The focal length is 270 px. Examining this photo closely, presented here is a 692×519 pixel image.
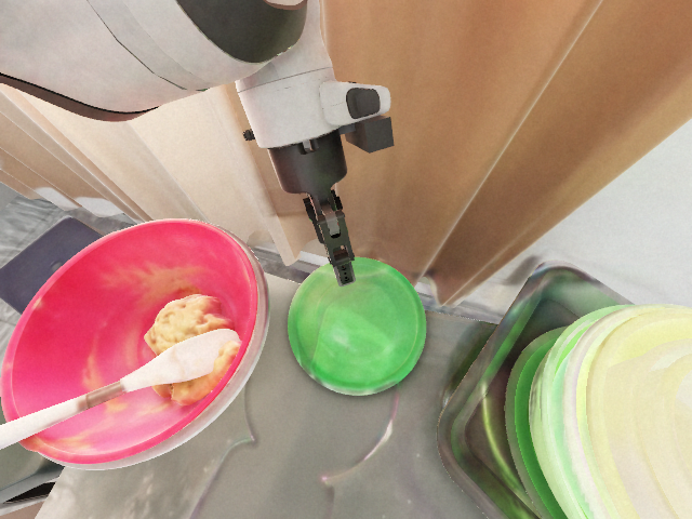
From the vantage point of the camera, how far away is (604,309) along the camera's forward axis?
0.294m

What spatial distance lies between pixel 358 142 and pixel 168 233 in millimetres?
269

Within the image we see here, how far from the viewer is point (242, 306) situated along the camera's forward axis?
365mm

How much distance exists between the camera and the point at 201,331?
0.330 metres

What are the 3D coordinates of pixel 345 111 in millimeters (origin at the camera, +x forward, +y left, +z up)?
(237, 0, 130)

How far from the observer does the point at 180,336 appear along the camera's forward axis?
0.328 m

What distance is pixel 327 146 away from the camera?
0.249 m

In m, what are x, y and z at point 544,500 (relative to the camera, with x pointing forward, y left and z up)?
(0.285, -0.210, -0.255)

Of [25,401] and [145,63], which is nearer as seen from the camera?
[145,63]

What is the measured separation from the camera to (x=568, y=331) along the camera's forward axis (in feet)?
0.932

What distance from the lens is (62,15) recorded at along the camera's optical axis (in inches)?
5.16

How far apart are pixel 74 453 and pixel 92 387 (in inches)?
3.96

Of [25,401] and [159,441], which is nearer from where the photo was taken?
[159,441]

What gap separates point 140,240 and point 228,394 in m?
0.234

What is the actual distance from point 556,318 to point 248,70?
0.470 metres

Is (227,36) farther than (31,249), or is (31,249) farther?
(31,249)

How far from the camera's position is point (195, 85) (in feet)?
0.543

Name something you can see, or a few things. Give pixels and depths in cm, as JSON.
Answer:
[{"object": "green round plastic lid", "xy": [357, 317], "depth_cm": 38.4}, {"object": "white spatula", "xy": [186, 353], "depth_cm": 30.2}]
